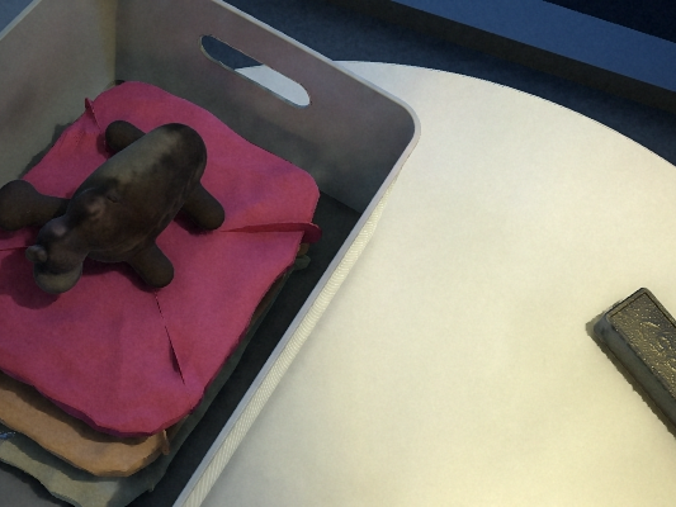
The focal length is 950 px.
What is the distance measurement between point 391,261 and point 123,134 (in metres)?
0.25

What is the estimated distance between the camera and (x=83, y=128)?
73.1 cm

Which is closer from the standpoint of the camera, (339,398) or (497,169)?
(339,398)

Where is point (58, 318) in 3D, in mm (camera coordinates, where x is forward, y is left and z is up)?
(658, 194, -45)

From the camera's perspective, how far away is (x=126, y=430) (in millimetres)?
635

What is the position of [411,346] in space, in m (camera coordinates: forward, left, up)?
(0.774, -0.060, -0.076)

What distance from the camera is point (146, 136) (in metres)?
0.67

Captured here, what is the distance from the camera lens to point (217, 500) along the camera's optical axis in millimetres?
699

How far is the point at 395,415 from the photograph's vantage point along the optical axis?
74.6cm

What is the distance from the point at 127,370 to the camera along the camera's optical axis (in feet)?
2.12

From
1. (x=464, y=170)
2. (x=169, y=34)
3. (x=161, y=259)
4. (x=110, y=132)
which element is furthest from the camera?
(x=464, y=170)

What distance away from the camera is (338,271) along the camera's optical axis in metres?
0.69

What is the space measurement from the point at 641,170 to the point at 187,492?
54.8cm

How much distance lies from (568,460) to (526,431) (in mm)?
39

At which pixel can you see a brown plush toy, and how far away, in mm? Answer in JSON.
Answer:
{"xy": [141, 203], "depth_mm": 637}

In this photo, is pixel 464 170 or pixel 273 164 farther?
pixel 464 170

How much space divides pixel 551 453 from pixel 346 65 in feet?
1.31

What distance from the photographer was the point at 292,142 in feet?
2.58
